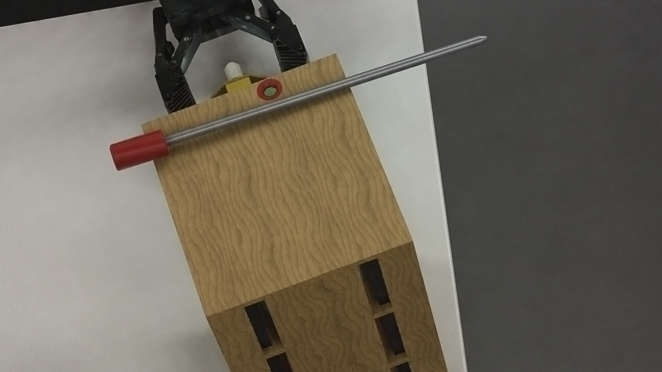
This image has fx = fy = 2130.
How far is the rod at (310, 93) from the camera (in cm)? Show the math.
Real span ≈ 29.9 cm
Opposite edges: (112, 158), (487, 37)
Span in the image = √((487 - 112)² + (158 - 37)²) = 394 px
Distance from the camera = focal length × real span / span in the image = 2130 × 29.9 / 394 = 161.6 cm
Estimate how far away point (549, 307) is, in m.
2.68
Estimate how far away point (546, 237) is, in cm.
273.2
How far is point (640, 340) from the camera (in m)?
2.64
